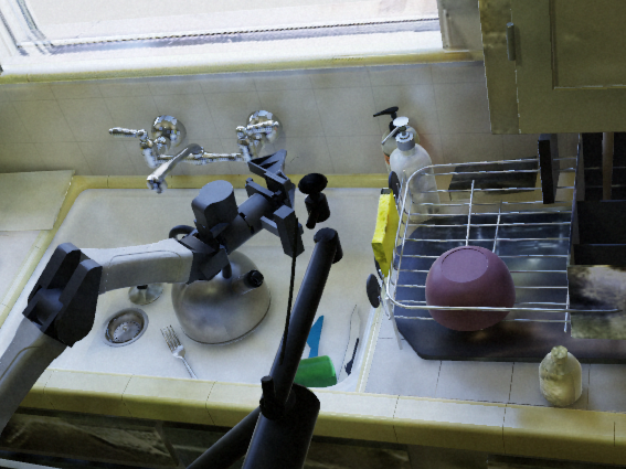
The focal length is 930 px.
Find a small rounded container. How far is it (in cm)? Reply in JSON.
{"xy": [555, 373], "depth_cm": 129.9}
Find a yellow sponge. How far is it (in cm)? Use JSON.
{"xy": [381, 242], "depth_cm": 140.4}
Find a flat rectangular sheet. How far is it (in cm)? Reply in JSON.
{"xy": [22, 193], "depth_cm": 200.9}
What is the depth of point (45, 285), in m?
1.382
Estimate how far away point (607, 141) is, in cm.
142.3
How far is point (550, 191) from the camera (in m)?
1.513
